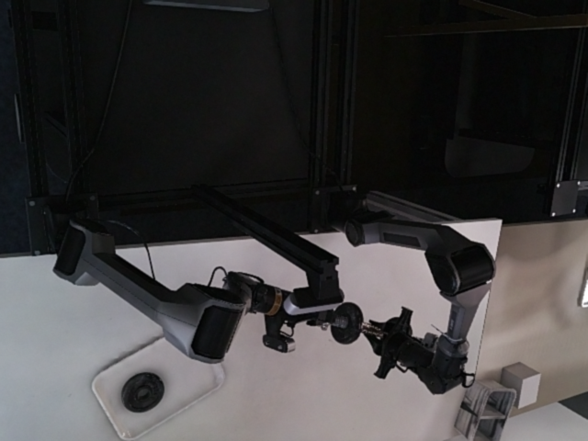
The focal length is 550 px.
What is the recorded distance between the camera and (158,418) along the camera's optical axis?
123.8 cm

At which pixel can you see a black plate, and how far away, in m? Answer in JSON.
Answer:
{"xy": [157, 388], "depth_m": 1.208}

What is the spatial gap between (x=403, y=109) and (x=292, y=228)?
0.690 meters

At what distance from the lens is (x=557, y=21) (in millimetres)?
1505

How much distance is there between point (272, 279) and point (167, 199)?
320 millimetres

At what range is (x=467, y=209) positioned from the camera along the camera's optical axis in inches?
103.89

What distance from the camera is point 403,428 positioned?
1.681 metres

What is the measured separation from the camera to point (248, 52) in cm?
115.2

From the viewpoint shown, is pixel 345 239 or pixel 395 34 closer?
pixel 345 239

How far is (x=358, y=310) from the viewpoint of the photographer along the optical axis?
1.185 m

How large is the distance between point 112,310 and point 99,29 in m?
0.551

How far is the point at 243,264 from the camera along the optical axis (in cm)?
125.6

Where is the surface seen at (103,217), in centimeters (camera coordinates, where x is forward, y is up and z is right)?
(179.7, 1.1, -62.6)

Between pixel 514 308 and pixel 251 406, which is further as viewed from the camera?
pixel 514 308

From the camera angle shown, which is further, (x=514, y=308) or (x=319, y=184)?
(x=514, y=308)

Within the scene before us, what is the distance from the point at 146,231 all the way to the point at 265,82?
2.925 feet

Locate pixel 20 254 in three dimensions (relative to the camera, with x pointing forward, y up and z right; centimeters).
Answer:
(102.6, -6.5, -51.2)

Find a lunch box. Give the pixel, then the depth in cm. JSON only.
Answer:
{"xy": [481, 412], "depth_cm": 171.2}

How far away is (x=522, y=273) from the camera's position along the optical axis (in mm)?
1778
